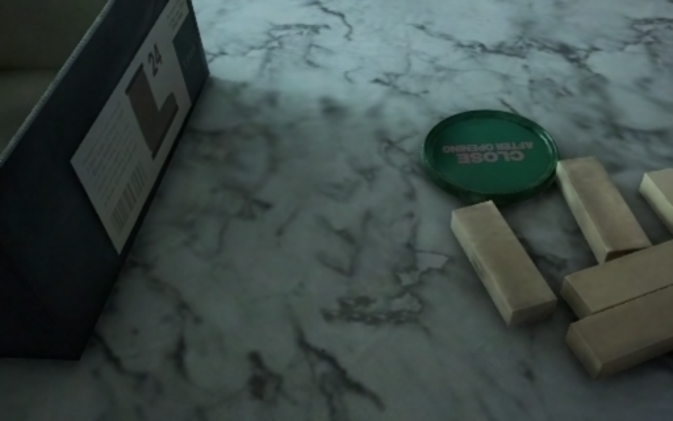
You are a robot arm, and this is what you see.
- is the green round lid at pixel column 459, row 153 nearer to camera compared to the wooden block at pixel column 514, row 265
Write 1 for yes and 0 for no.
- 0
- Distance, the wooden block at pixel column 514, row 265 to the green round lid at pixel column 459, row 153, in meters?
- 0.106 m
- From the camera, how far is point column 313, row 23, in meters?
- 0.561 m
- Point column 606, row 272 is how far from the camera, in meters?
- 0.332 m
